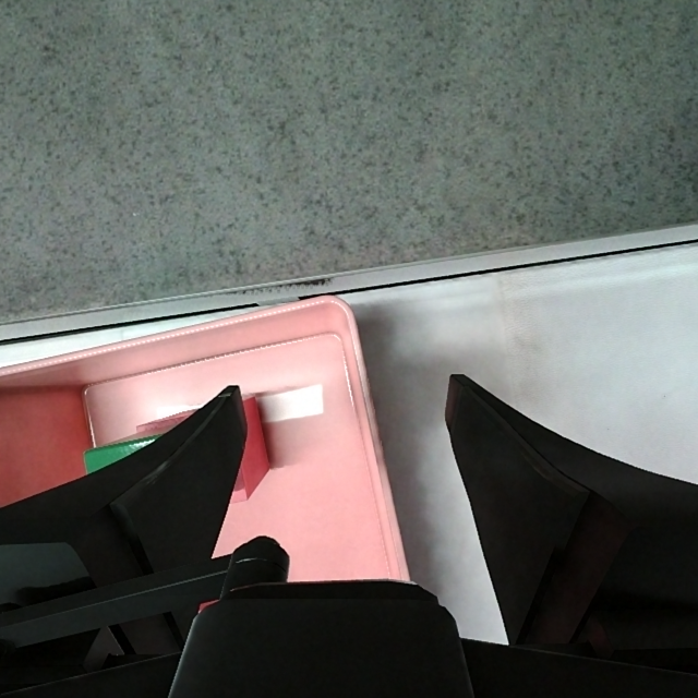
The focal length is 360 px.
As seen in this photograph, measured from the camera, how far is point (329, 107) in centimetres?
19.9

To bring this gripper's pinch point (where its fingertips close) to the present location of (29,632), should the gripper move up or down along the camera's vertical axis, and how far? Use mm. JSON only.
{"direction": "down", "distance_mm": 21}

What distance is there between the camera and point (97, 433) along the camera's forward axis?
0.28 metres

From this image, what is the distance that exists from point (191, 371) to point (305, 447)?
0.359 feet

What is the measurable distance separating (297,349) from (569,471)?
237 millimetres

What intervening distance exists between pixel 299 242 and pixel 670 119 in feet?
0.71

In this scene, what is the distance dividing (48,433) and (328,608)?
1.010 feet

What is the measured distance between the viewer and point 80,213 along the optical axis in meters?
0.20

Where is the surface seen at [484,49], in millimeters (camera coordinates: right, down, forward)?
(76, -167, 200)

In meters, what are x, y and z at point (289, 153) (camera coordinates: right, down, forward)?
(-0.033, -0.109, 0.199)

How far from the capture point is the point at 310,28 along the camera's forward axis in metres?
0.20

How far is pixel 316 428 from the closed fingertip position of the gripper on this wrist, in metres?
0.17

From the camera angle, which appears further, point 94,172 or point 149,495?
point 94,172

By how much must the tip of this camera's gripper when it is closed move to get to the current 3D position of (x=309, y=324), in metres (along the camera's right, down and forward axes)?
(-0.025, -0.033, 0.111)

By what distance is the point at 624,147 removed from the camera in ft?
0.65

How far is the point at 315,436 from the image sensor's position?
28.3 centimetres

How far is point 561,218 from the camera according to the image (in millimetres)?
196

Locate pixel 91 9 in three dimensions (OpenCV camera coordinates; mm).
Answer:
(-146, -192, 203)

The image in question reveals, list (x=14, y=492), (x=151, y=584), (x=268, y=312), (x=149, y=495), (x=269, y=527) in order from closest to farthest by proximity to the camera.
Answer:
(x=151, y=584)
(x=149, y=495)
(x=268, y=312)
(x=14, y=492)
(x=269, y=527)

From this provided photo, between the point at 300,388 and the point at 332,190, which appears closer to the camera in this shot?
the point at 332,190

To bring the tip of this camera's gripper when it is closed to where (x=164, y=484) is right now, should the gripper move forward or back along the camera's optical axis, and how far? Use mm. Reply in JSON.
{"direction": "back", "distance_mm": 53}

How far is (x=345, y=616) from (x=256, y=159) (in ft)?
0.72

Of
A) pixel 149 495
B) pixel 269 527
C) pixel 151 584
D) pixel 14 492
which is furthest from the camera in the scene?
pixel 269 527

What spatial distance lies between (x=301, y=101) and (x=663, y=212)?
0.682 ft

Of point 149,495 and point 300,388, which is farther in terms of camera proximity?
point 300,388

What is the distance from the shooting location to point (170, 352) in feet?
0.75

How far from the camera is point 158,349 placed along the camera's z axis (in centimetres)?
21.0
